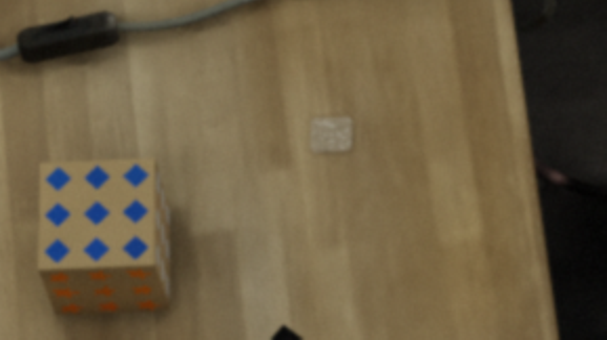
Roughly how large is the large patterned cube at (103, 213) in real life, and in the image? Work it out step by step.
Real span ≈ 9.4 cm
Endpoints: (103, 159), (103, 312)
Apparent span = 312 - 159 = 153 px
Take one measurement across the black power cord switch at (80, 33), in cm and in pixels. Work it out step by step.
Real span ≈ 6.1 cm
Endpoints: (19, 47), (117, 25)
Apparent span = sqrt((117 - 19)^2 + (47 - 25)^2) = 100 px
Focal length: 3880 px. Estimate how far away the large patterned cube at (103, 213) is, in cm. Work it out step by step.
Depth = focal length * real span / apparent span = 3880 * 9.4 / 153 = 238.4 cm
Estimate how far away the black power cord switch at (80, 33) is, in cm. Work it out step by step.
Depth = focal length * real span / apparent span = 3880 * 6.1 / 100 = 236.7 cm
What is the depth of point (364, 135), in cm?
233.6
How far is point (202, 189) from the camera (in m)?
2.34
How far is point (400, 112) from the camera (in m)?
2.34
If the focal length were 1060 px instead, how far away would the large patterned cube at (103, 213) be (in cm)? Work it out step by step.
Depth = focal length * real span / apparent span = 1060 * 9.4 / 153 = 65.1 cm
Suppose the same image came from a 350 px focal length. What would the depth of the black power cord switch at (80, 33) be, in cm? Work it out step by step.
Depth = focal length * real span / apparent span = 350 * 6.1 / 100 = 21.4 cm
